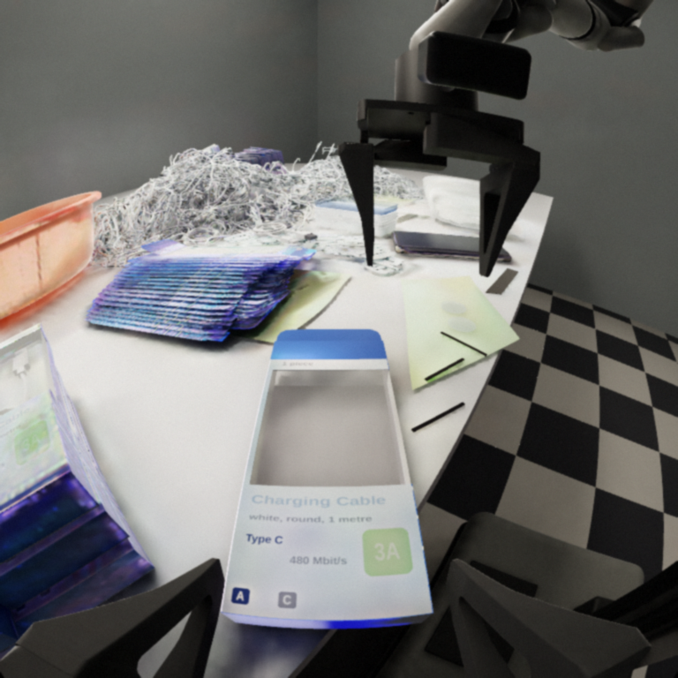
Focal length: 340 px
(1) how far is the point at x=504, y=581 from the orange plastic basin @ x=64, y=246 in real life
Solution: 87.1cm
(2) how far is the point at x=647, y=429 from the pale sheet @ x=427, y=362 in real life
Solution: 145.0cm
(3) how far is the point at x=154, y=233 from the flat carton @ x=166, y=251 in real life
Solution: 16.5cm
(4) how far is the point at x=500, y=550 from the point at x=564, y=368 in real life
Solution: 110.3cm
